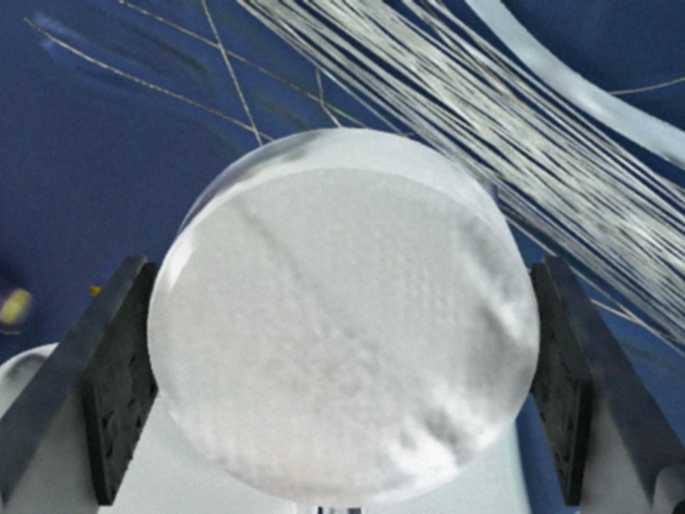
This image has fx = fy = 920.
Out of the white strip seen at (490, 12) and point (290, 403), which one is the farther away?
The farther one is the white strip seen at (490, 12).
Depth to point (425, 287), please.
Estimated at 158 mm.
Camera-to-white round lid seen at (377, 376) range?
Around 165 mm.
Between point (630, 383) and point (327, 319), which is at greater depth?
Looks like point (327, 319).
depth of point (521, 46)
That's 302 mm.
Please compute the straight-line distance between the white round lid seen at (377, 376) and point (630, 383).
Around 49 mm.
